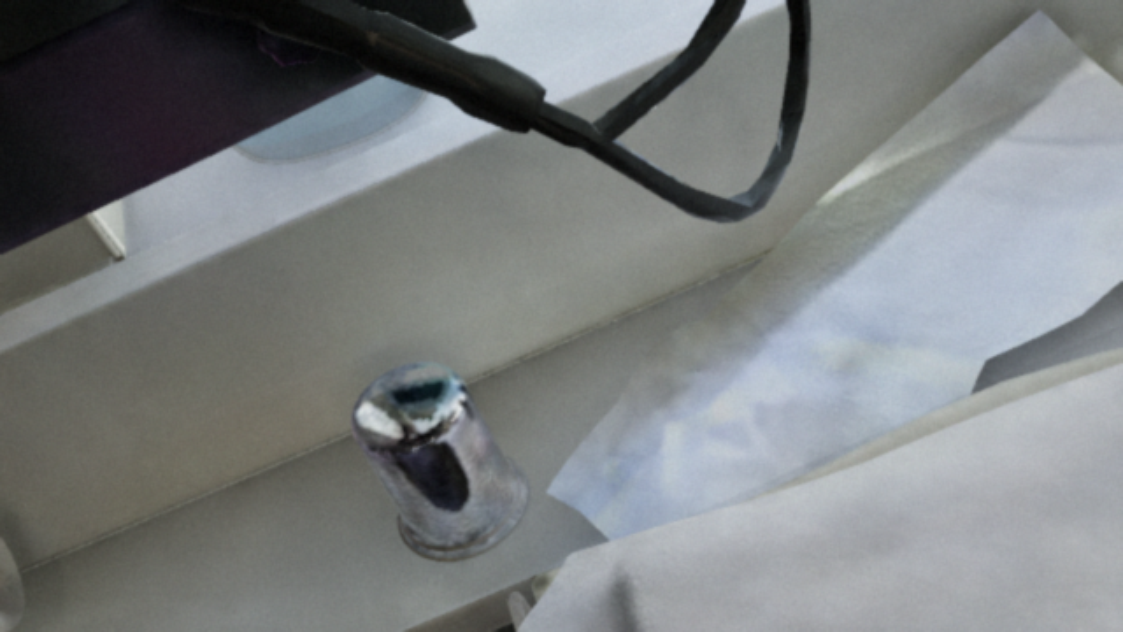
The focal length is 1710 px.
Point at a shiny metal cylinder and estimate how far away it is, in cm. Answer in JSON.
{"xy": [402, 446], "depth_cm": 55.3}
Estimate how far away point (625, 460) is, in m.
0.534
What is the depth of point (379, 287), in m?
0.608
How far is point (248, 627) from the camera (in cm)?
60.9
